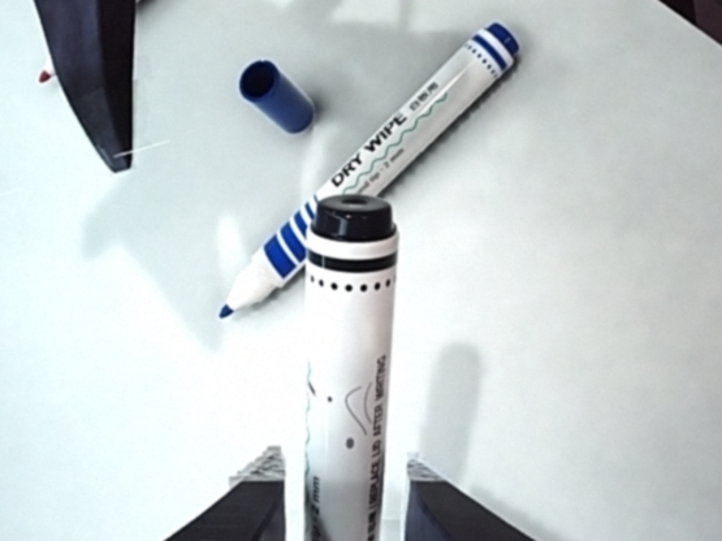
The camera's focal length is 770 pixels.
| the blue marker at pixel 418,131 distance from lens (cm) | 25 |
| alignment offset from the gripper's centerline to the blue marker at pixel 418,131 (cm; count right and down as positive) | (+3, -4) |
